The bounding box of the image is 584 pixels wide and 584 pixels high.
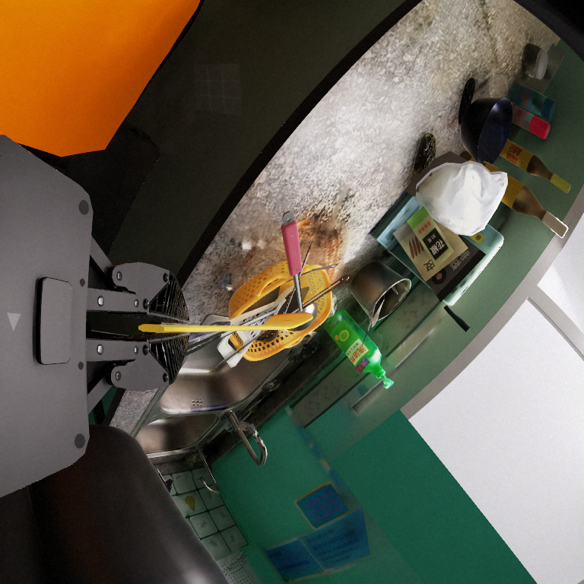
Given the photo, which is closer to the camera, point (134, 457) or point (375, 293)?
point (134, 457)

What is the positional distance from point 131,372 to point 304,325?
50.7cm

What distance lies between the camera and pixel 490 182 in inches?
19.32

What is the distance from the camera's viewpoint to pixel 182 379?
90.6cm

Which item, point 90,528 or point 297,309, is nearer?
point 90,528

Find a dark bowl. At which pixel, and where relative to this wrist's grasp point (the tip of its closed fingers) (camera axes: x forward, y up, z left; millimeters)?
(486,144), offset (426, 450, -638)

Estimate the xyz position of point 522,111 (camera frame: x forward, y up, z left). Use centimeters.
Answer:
(55.9, 55.7, -71.0)

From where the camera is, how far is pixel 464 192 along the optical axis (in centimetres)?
52.2

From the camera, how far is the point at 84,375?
6.5 centimetres

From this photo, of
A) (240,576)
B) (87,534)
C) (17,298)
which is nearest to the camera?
(17,298)

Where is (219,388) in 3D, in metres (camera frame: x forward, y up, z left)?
(0.989, -0.351, 0.265)

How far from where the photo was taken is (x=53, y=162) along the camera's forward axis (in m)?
0.550

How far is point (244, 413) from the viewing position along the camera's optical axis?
1.051 meters

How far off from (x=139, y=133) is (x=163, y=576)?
3.253 feet

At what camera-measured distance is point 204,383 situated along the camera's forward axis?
0.964 m

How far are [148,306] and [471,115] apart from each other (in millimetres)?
765

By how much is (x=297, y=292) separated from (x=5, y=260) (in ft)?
1.605

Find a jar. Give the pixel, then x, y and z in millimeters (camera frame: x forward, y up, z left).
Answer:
[530, 69], at (489, 713, -764)

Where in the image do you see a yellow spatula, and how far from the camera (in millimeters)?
(291, 323), 381 millimeters

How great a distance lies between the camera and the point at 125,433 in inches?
10.96

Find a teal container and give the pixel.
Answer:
(425,223)

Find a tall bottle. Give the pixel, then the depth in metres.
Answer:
(519, 195), 0.547 metres
